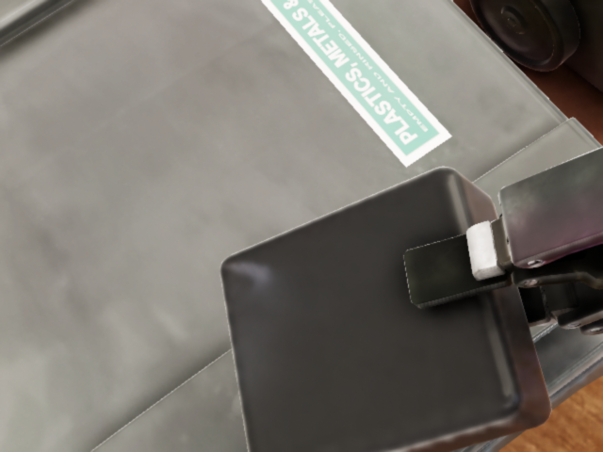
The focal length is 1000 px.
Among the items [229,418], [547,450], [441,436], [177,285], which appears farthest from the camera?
[547,450]

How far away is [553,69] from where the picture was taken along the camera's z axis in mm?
1527

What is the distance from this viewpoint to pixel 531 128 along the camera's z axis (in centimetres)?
54.7

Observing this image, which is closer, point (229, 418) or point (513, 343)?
point (513, 343)

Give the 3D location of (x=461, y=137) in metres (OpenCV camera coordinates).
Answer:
(0.087, -0.049, 0.549)

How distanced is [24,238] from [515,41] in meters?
1.159

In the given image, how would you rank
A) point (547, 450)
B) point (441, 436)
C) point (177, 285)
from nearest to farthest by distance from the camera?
1. point (441, 436)
2. point (177, 285)
3. point (547, 450)

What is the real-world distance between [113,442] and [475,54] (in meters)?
0.290

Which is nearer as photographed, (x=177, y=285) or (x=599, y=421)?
(x=177, y=285)

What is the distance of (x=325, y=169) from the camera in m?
0.549

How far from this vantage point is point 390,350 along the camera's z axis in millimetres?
376

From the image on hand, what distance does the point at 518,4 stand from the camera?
1.481 meters

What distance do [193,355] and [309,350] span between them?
134mm

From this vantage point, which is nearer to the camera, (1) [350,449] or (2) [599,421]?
(1) [350,449]

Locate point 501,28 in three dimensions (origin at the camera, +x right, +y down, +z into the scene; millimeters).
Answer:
(313, -309, 1571)

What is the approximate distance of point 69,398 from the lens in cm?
51.5

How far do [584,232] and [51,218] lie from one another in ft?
1.093

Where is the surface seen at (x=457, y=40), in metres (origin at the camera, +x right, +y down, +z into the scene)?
(0.089, -0.107, 0.575)

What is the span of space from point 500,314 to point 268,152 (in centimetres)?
22.4

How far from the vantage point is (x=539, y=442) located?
136.1 cm

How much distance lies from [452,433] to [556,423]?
3.495 ft

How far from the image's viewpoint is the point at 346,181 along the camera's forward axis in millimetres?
545

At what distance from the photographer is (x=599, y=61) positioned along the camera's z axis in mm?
1498
